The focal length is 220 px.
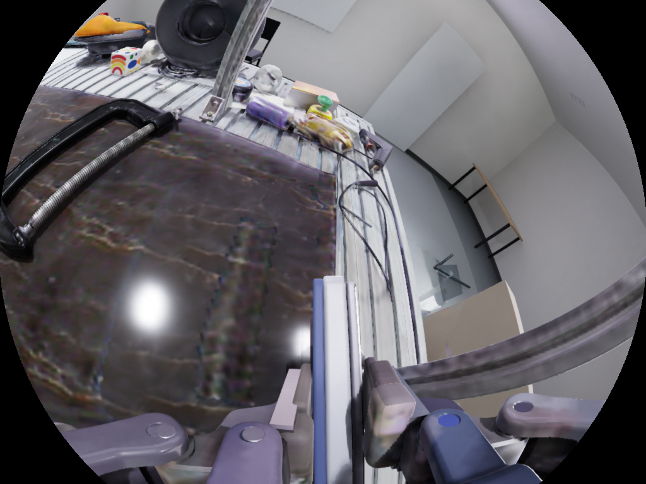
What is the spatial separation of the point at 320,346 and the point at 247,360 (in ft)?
0.451

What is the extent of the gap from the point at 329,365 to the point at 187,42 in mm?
593

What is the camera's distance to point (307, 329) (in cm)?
21.9

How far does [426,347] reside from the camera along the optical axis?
122.6 centimetres

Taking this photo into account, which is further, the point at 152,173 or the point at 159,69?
the point at 159,69

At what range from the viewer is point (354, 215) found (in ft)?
1.189

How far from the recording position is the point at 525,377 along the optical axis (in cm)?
6.6

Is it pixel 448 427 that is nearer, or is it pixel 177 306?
pixel 448 427

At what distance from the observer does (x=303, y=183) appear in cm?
33.6

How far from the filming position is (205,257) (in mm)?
200

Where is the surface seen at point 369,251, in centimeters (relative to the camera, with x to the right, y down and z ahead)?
(7.2, 1.5, 34.0)

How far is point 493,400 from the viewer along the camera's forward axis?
2.277 feet

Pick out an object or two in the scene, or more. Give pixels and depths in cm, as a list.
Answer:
- whitish ball [267, 75]: 40.7 cm
- glue gun [383, 148]: 54.6 cm
- colourful patterned cube [138, 68]: 27.2 cm
- purple cylinder [278, 116]: 36.6 cm
- gold packet [317, 132]: 39.2 cm

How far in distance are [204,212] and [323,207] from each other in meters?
0.172

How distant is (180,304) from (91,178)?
7.70 inches

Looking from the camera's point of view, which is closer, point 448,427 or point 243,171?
point 448,427

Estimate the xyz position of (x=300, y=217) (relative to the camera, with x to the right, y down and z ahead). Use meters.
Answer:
(-0.030, -0.032, 0.296)

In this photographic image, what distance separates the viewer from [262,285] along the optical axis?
0.219 meters
